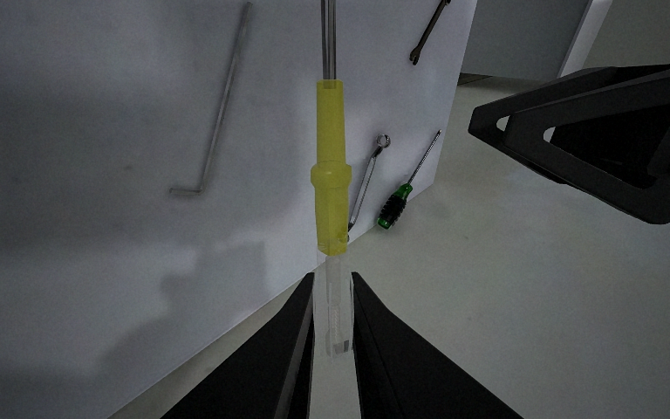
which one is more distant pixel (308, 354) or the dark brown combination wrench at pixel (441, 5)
Looks like the dark brown combination wrench at pixel (441, 5).

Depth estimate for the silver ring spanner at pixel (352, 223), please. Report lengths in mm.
The camera is 467 mm from the silver ring spanner at pixel (352, 223).

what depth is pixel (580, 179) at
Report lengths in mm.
Roughly 125 mm from the viewpoint.

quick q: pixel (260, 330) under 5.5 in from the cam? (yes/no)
yes

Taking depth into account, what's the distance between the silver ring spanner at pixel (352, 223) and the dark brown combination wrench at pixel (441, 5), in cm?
Around 37.1 cm, point to point.

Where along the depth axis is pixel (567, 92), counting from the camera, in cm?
Pixel (567, 92) sits about 15.3 cm away.

